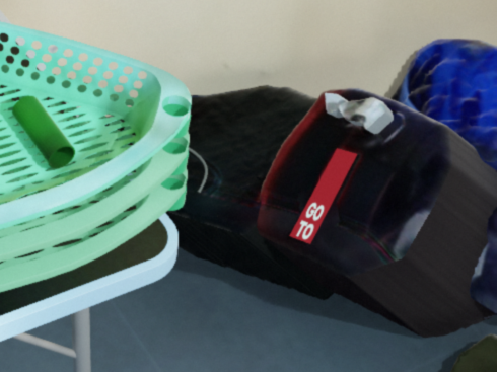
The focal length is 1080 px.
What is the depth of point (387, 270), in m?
1.696
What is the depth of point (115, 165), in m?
1.038
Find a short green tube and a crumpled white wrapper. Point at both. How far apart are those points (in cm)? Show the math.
Short green tube: at (28, 105), depth ≈ 109.4 cm
Crumpled white wrapper: at (377, 113), depth ≈ 165.4 cm
Gap in the image plane ≈ 46.3 cm
Depth gap = 165.4 − 109.4 = 56.0 cm
Total distance = √(gap in the image plane² + depth gap²) = √(46.3² + 56.0²) = 72.7 cm
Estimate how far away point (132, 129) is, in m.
1.134
